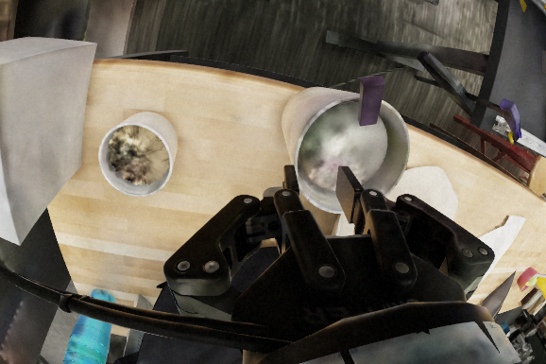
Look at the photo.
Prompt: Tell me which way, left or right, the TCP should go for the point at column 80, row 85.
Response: left

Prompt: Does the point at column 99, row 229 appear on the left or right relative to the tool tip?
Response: left

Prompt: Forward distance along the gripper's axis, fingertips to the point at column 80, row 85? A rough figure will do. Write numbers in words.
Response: nine centimetres

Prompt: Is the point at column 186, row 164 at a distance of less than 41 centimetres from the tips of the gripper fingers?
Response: yes

